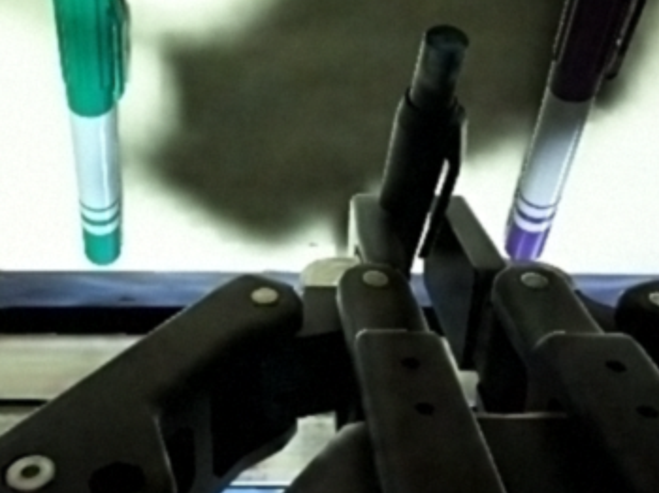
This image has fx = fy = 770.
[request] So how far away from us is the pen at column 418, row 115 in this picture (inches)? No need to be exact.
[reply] 5in.
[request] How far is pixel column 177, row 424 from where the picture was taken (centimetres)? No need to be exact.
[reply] 10cm.
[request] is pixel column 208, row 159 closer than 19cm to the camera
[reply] No.
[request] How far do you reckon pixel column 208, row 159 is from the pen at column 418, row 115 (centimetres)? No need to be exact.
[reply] 15cm.
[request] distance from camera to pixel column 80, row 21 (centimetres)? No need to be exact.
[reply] 20cm.
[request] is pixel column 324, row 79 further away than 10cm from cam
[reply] Yes.
